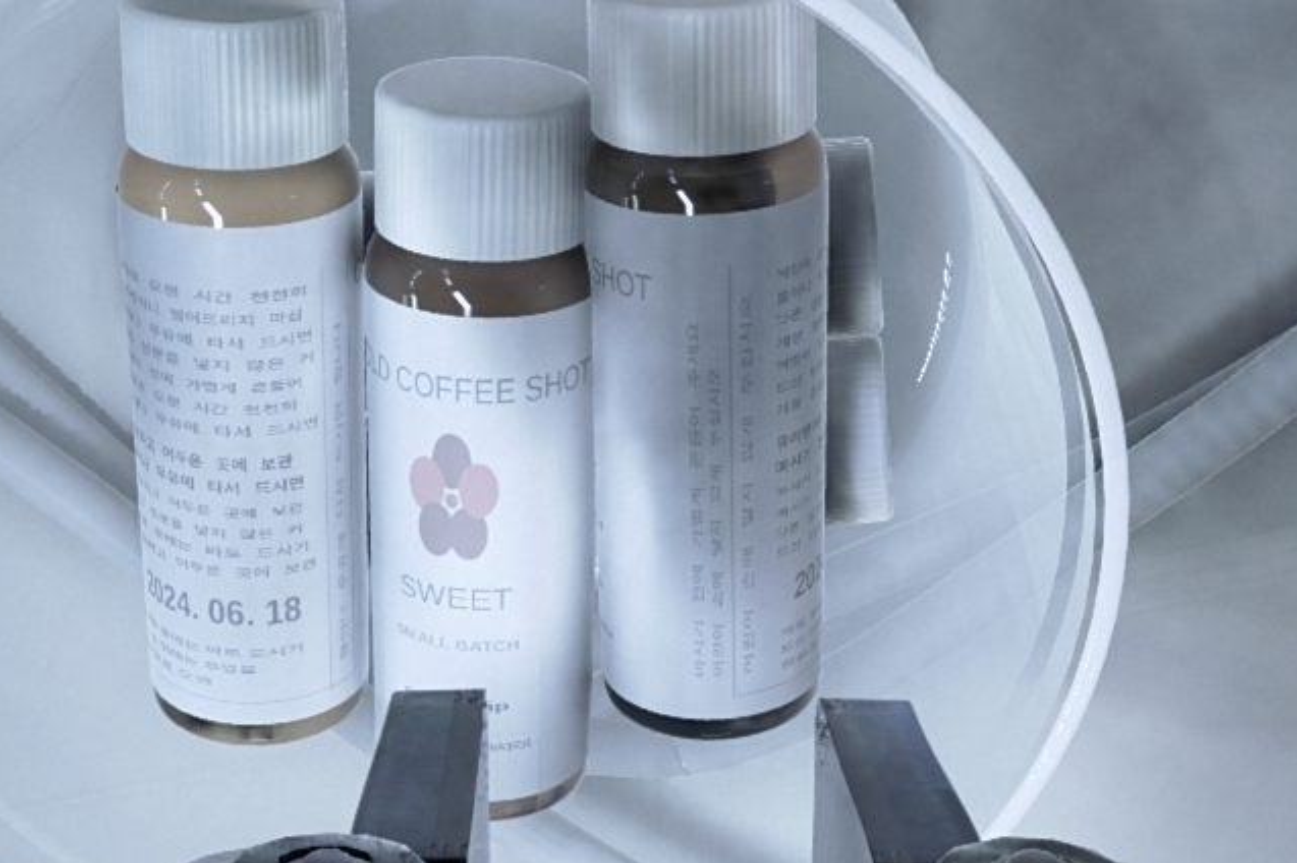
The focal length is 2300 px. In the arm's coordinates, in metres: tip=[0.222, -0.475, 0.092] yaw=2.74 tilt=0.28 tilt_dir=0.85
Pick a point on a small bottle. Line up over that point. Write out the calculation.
Small bottle: at (711, 408)
Where the gripper would land: (684, 470)
Offset right in the picture: about 0.003 m
Offset up in the picture: about 0.007 m
Picture right, in the arm's axes = (cos(yaw), sin(yaw)) = (cos(2.74), sin(2.74)) = (-0.920, 0.391)
Picture up, in the arm's axes = (-sin(yaw), cos(yaw)) = (-0.391, -0.920)
Move = offset right * picture right + offset up * picture up = 0.003 * (-0.920, 0.391) + 0.007 * (-0.391, -0.920) = (-0.005, -0.005) m
New position = tip + move = (0.222, -0.475) + (-0.005, -0.005) = (0.217, -0.480) m
Distance to move = sqrt((-0.005)^2 + (-0.005)^2) = 0.007 m
Lined up before moving (within 0.02 m)? 0.007 < 0.02, so yes
